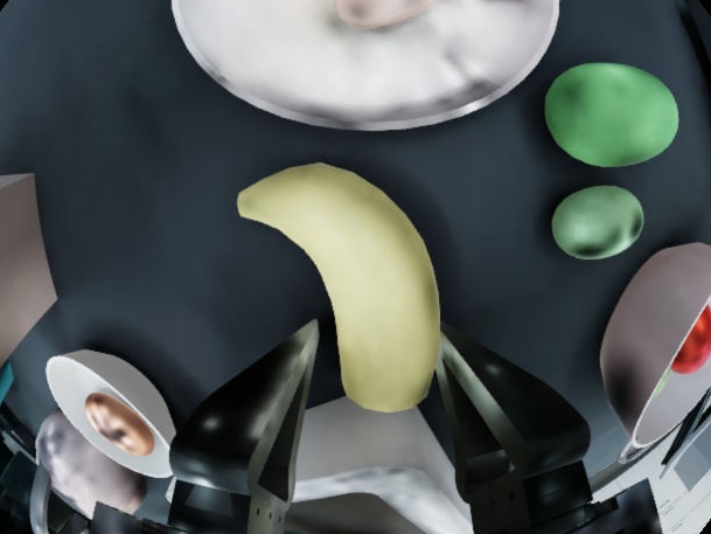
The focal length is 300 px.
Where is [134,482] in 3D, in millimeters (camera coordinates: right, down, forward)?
(-193, 188, 164)

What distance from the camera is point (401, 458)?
9.4cm

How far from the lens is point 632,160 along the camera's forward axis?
0.236ft

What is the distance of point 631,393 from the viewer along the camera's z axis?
91 mm

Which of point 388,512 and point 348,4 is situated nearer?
point 348,4

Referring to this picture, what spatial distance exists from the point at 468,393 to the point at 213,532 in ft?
0.254

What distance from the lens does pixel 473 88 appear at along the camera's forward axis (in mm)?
78

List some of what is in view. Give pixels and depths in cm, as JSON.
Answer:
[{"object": "green vegetable", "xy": [594, 119], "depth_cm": 6.5}, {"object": "yellow banana", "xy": [378, 375], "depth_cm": 8.9}, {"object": "brown food", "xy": [116, 418], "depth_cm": 12.4}]

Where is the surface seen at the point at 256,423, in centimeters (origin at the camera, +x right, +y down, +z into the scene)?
(-2.3, 3.6, 6.0)

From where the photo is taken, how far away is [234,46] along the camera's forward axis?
2.98 inches

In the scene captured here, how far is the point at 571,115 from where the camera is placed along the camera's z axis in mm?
69

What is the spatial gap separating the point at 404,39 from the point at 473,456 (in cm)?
13.9

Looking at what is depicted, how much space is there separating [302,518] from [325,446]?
55 millimetres

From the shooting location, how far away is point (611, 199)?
3.13 inches

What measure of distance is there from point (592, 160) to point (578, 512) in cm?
10.6

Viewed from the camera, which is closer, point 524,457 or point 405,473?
point 524,457

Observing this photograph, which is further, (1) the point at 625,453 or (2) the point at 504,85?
(1) the point at 625,453

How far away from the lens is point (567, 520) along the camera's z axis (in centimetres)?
3.9
